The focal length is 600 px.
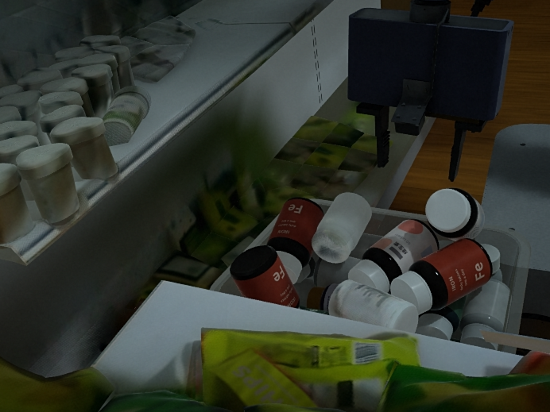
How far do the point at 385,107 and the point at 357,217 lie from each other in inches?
7.23

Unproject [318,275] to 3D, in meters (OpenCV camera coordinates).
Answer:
(0.056, 0.089, 0.772)

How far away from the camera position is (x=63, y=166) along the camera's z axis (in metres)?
0.65

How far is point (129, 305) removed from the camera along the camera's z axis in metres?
1.23

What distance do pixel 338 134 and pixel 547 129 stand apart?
61.4 centimetres

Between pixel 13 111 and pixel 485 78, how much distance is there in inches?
21.99

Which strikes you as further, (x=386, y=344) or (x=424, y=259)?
(x=424, y=259)

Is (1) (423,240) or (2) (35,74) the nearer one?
(1) (423,240)

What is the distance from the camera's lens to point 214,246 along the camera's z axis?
1.44 metres

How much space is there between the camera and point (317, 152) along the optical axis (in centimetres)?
172.8

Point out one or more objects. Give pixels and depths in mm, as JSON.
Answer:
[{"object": "lidded jar", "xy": [80, 141], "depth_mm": 693}, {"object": "yellow chip bag", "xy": [13, 410], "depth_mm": 390}]

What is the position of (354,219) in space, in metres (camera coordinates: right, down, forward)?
(0.100, 0.017, 0.760)

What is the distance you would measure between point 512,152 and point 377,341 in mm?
1047

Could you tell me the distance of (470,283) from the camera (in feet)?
2.14

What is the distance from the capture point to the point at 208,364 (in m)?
0.41

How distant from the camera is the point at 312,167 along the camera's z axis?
1.67 metres

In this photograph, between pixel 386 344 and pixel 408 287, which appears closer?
pixel 386 344

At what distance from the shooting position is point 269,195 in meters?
1.59
